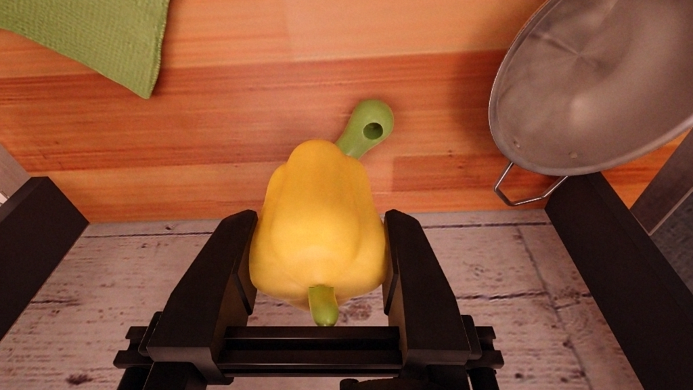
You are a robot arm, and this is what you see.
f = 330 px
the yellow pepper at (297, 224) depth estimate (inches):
3.8
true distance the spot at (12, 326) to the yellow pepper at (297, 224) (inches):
8.2
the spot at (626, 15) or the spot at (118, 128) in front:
spot at (626, 15)
